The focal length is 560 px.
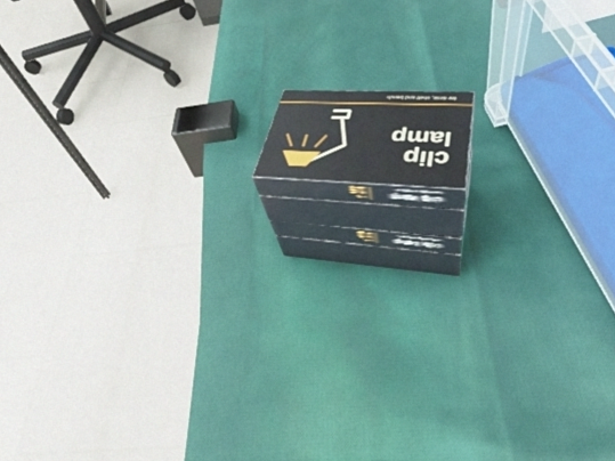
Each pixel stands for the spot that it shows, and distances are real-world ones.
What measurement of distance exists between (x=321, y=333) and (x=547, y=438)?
6.43 inches

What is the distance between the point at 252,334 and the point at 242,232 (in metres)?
0.10

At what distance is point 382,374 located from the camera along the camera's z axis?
1.306 feet

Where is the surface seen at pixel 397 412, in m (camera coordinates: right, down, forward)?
(0.060, 0.122, 0.382)

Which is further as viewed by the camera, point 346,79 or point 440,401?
point 346,79

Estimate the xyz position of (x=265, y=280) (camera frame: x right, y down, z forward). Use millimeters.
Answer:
(-34, 40, 461)

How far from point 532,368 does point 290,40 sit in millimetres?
435

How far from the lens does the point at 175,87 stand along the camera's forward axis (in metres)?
1.81

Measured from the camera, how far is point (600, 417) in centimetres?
35.8

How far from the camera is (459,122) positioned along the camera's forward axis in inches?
14.98

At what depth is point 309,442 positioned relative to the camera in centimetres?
38.1

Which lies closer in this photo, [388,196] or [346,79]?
[388,196]

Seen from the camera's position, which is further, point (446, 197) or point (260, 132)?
point (260, 132)

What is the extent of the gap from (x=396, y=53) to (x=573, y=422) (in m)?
0.39

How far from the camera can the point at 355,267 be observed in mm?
452

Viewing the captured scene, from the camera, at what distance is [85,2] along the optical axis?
5.788 ft

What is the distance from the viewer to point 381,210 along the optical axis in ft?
1.26
